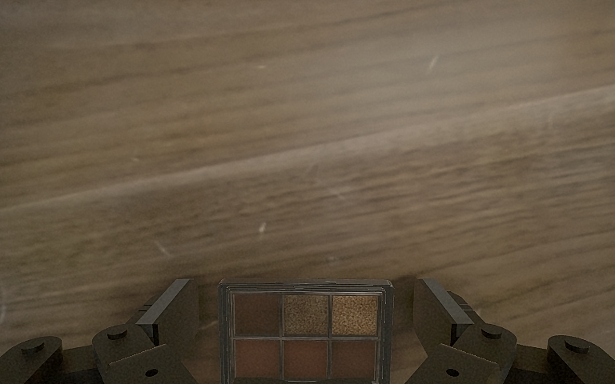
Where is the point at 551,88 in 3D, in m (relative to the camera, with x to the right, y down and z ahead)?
(0.090, -0.038, 0.137)

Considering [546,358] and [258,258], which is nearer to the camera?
[546,358]

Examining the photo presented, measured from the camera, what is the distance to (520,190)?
5.60 inches

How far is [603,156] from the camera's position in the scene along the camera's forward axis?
140 mm

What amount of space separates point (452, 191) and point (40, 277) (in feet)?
0.547

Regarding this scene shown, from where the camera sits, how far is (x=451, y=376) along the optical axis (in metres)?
0.074

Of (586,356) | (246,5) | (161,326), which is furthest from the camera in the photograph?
(246,5)

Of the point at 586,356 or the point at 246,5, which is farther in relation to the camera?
the point at 246,5

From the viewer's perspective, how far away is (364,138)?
0.459ft

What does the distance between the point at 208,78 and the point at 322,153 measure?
5.0cm

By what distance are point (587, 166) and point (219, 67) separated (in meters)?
0.143

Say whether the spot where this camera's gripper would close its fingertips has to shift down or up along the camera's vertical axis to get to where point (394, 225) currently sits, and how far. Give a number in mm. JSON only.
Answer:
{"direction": "up", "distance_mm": 29}

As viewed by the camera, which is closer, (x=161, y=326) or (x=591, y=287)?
(x=161, y=326)

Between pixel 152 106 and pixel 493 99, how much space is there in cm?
12.7

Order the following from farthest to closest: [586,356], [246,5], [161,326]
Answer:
[246,5] → [161,326] → [586,356]

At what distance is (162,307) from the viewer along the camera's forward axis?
4.61 inches

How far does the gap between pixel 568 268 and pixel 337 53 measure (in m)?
0.123

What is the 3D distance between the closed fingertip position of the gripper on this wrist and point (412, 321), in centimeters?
4.4

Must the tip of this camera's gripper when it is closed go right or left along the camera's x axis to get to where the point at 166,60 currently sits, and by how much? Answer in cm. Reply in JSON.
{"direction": "left", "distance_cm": 5.1}

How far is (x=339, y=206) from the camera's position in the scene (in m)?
0.144

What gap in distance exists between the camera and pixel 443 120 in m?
0.139

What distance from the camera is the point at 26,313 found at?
151 mm

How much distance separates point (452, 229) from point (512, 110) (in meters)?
0.050

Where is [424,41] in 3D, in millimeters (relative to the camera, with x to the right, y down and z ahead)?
(42, -55, 134)

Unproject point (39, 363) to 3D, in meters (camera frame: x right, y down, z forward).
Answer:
(-0.063, 0.040, 0.087)

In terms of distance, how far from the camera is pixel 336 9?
133 millimetres

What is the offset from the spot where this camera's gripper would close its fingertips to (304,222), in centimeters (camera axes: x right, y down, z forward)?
(0.0, -3.0, -0.6)
